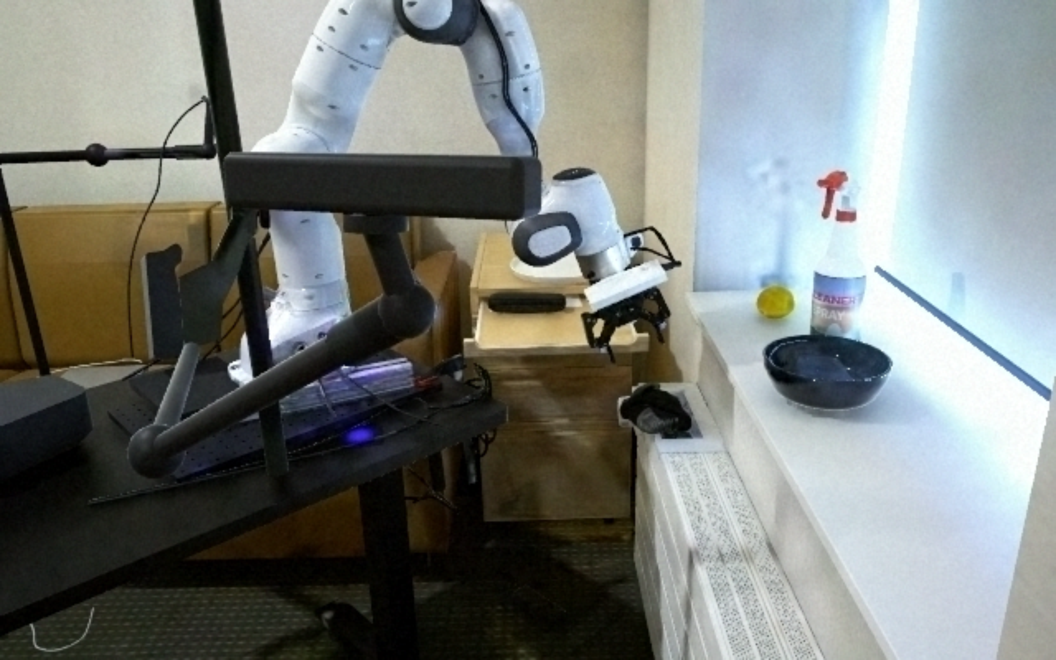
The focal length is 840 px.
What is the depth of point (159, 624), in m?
2.017
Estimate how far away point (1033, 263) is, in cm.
122.6
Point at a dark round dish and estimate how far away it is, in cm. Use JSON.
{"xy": [835, 362], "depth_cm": 133.9}
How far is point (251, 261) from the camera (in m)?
1.063
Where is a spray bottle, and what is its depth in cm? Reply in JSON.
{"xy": [843, 287], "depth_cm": 139.0}
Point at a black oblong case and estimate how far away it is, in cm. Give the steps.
Position in the image: (548, 299)
Edge pixels: (487, 302), (565, 302)
Size in the image = 565 - 487 = 78 px
Actual size ≈ 18.2 cm
Depth = focal length × actual size / size in the image = 840 × 18.2 / 78 = 196.0 cm
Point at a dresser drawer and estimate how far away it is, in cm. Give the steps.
Position in the image: (527, 451)
Edge pixels: (481, 472), (629, 467)
Size in the image = √((629 - 481)² + (472 - 467)²) = 148 px
Actual size ≈ 38.2 cm
Depth = focal length × actual size / size in the image = 840 × 38.2 / 148 = 216.8 cm
